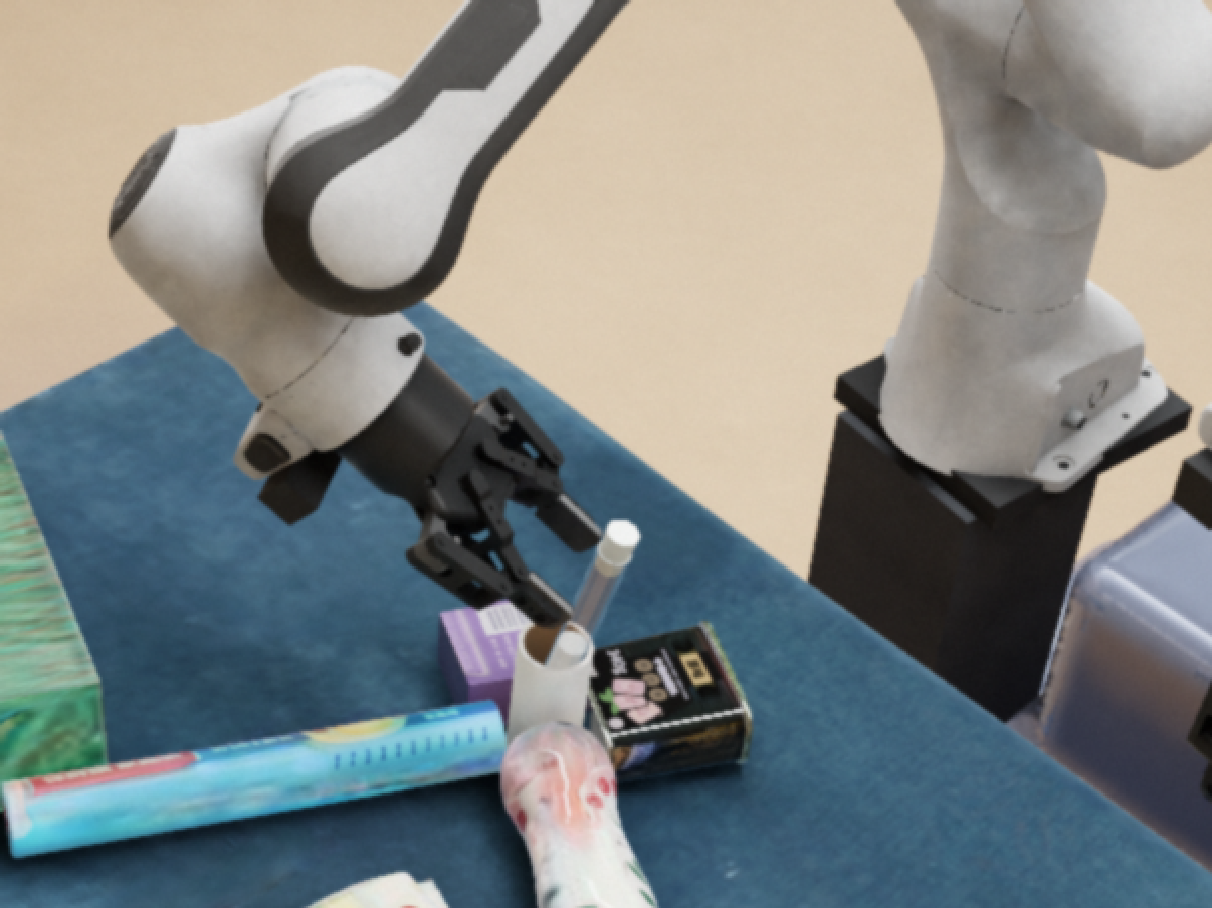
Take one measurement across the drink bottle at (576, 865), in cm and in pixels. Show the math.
True size ≈ 5.9 cm
Edges: (534, 879), (630, 848)
Size in pixels = √((630 − 534)² + (879 − 848)²) = 101 px
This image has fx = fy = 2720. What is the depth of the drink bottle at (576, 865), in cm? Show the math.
Distance from the camera = focal length × true size / size in pixels = 2720 × 5.9 / 101 = 158.9 cm
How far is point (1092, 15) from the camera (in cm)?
164.1
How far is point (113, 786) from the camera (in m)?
1.591
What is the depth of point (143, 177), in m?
1.425
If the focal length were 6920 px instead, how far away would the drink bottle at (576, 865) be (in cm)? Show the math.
Distance from the camera = focal length × true size / size in pixels = 6920 × 5.9 / 101 = 404.2 cm
